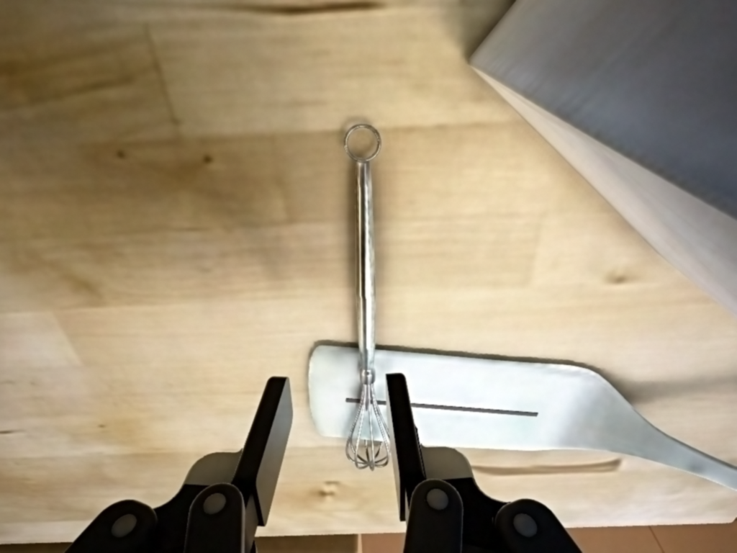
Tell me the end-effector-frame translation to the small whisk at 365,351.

Right by 0.9 cm; down by 1.2 cm; forward by 3.5 cm.

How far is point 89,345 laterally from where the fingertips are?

Left by 11.6 cm.

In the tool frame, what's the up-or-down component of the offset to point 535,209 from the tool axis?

Up by 5.0 cm.

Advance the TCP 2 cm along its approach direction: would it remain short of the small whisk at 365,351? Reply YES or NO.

YES.

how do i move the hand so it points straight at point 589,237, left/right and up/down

Right by 9.5 cm; up by 3.8 cm.

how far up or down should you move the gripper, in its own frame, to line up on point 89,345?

Down by 1.6 cm.

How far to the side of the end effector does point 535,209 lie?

Right by 7.2 cm.

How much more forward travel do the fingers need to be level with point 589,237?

4.3 cm.

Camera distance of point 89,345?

18.8 cm.

